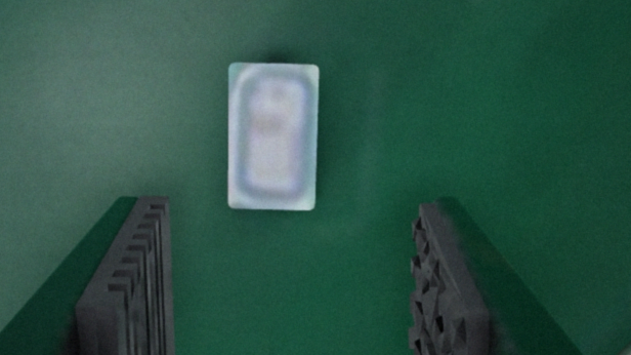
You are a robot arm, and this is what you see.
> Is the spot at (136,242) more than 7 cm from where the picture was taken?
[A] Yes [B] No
[A] Yes
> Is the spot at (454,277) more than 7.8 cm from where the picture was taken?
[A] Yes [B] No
[A] Yes
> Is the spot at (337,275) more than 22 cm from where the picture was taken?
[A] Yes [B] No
[B] No
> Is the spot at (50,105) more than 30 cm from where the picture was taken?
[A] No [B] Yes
[A] No
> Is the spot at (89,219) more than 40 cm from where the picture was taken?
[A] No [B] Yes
[A] No
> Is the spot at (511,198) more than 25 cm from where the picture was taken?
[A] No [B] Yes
[A] No
